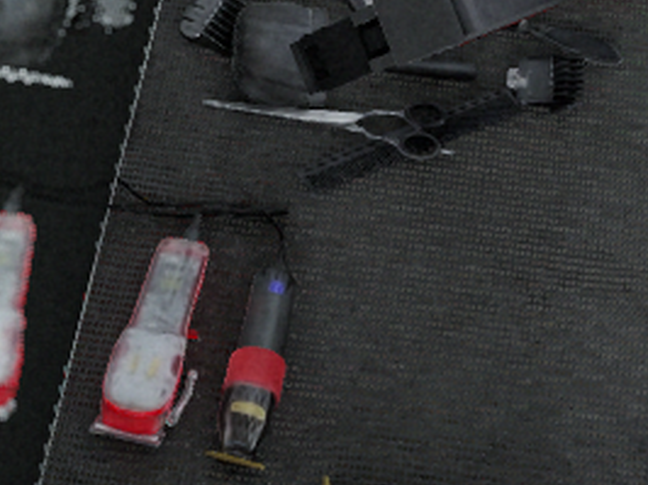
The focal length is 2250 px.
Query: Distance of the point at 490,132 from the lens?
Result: about 165 cm
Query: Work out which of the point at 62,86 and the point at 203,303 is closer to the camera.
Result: the point at 62,86
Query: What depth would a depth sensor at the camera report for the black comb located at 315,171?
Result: about 161 cm
